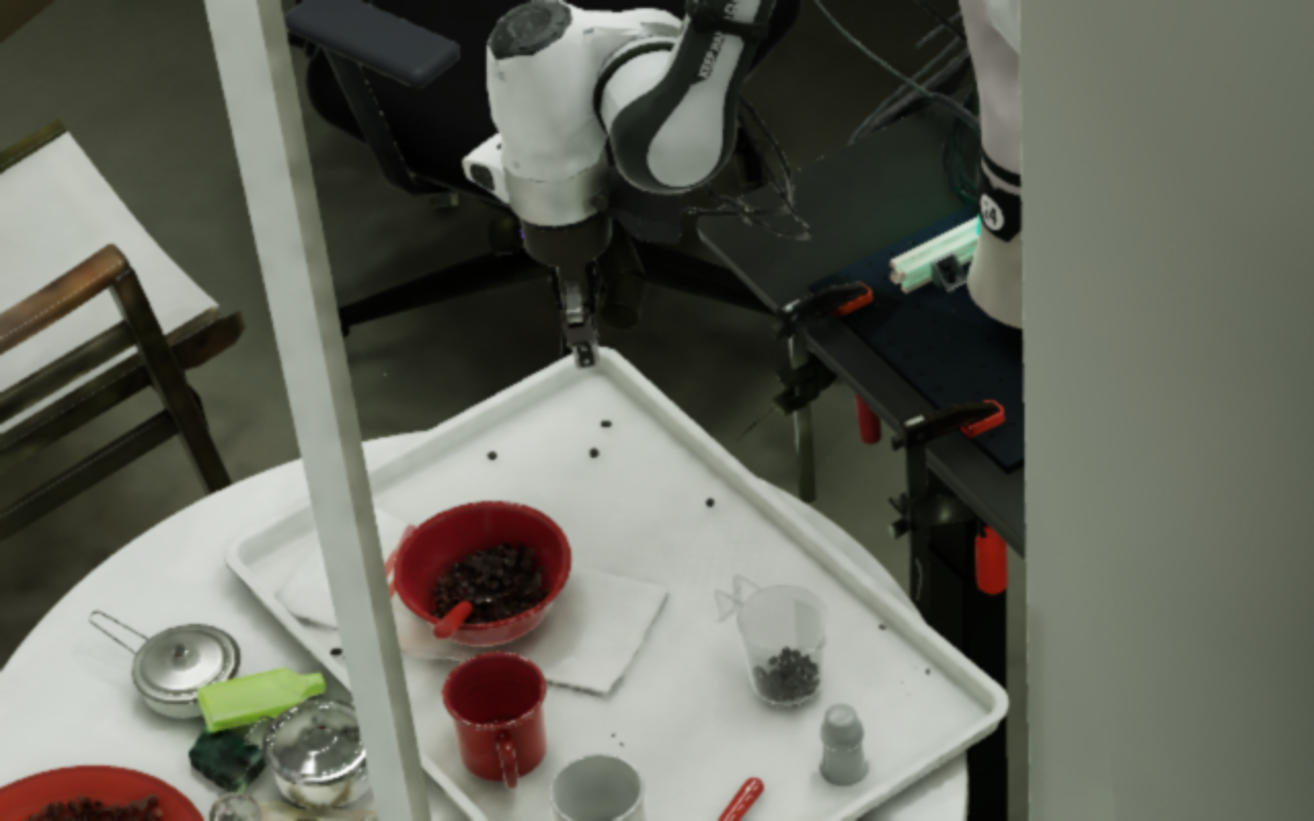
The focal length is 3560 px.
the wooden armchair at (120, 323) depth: 397 centimetres
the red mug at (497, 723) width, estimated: 8 centimetres
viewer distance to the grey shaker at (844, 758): 309 centimetres
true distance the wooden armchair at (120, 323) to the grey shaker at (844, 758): 123 centimetres
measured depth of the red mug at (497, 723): 319 centimetres
